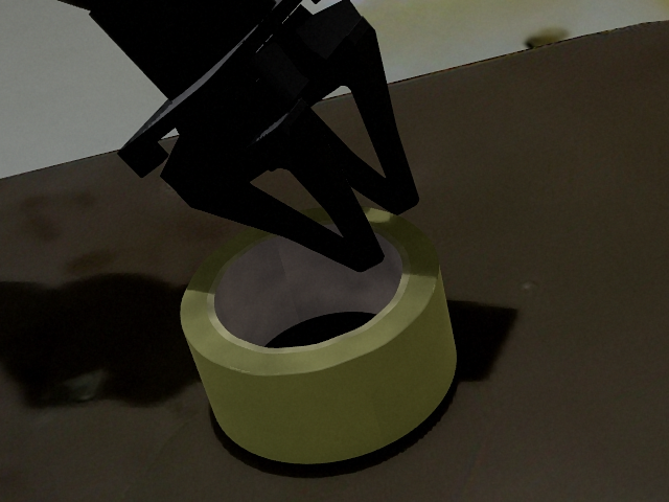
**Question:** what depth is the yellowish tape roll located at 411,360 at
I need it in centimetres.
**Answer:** 42.9 cm

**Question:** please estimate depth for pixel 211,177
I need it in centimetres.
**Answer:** 44.5 cm

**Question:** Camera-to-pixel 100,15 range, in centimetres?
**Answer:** 43.7 cm

